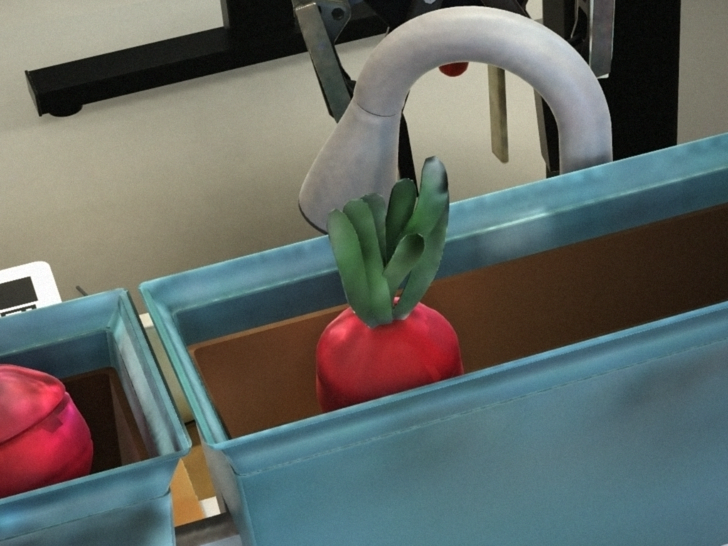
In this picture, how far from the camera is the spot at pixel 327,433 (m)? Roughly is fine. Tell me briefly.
The spot at pixel 327,433 sits 0.6 m from the camera.
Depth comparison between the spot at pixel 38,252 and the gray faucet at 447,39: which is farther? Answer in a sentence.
Between the spot at pixel 38,252 and the gray faucet at 447,39, the object deeper in the scene is the spot at pixel 38,252.
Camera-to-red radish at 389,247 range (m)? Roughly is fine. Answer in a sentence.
The distance between the lens and the red radish at 389,247 is 0.6 m.
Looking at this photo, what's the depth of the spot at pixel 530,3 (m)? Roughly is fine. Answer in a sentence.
The image puts the spot at pixel 530,3 at a depth of 2.4 m.
